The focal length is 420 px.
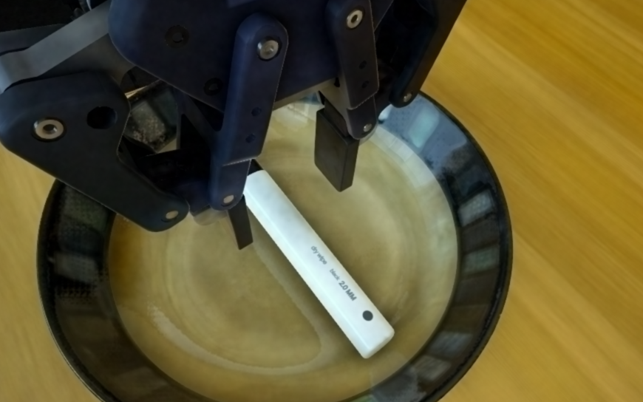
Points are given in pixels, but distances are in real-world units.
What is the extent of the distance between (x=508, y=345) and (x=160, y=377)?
0.169m

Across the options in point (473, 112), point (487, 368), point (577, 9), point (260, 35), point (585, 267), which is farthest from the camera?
point (577, 9)

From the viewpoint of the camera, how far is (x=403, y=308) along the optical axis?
0.203 meters

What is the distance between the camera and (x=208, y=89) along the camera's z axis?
0.104m

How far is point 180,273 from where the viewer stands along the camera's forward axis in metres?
0.214

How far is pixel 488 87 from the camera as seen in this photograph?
12.93 inches

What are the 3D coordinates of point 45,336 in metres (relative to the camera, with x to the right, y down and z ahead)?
(-0.134, 0.066, 0.210)

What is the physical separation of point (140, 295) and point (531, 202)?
236mm

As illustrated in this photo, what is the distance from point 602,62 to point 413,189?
25.5 cm

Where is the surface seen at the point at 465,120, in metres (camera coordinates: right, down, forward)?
(0.108, -0.060, 0.306)

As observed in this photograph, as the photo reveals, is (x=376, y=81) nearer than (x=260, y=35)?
No

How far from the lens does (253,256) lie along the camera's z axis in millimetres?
223

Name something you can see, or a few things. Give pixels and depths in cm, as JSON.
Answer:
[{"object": "white marker", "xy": [260, 190], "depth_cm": 21.4}]

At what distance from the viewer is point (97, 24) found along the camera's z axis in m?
0.089

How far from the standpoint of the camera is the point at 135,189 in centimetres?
11.1

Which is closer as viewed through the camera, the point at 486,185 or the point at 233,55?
the point at 233,55

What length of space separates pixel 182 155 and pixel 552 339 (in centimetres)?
20.7

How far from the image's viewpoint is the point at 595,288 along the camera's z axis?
0.235 metres
